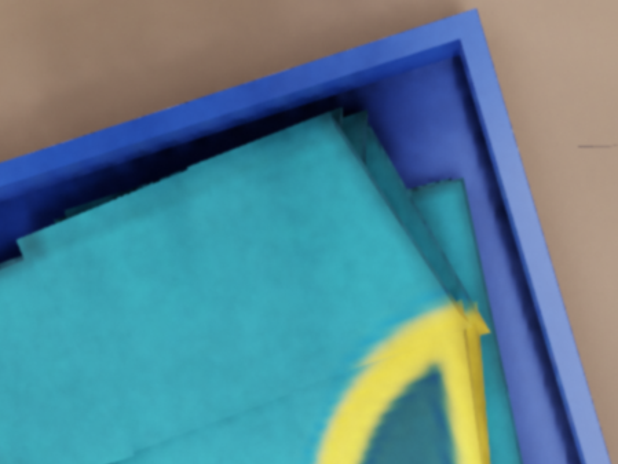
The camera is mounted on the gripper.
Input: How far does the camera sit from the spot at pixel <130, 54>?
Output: ~0.365 m
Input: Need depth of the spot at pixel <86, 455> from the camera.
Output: ~0.346 m
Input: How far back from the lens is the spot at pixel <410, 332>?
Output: ~0.323 m
